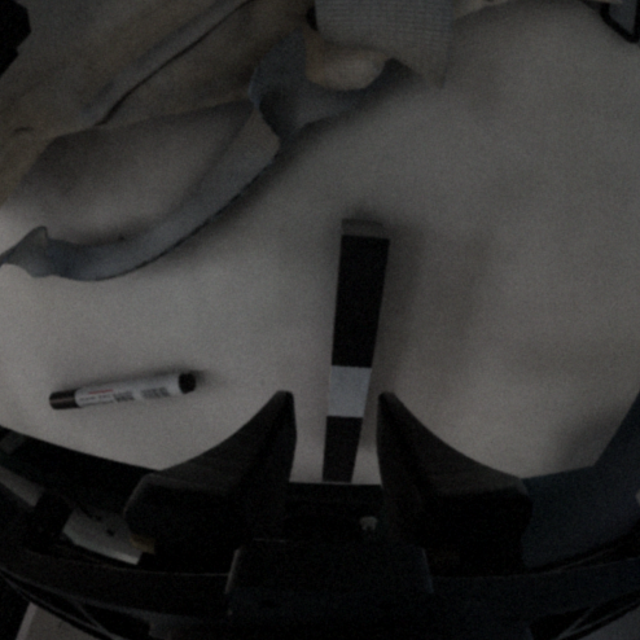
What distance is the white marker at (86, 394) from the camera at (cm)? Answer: 19.5 cm or so.
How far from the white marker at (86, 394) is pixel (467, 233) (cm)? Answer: About 24.9 cm.
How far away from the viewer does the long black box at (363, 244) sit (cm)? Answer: I'd say 12.0 cm.
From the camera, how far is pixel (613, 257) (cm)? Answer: The camera is 13.9 cm from pixel (613, 257).
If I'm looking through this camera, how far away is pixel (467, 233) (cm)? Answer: Somewhere near 14.3 cm.
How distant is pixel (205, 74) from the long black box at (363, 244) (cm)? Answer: About 8.6 cm, straight-line.
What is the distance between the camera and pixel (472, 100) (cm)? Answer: Approximately 11.4 cm.
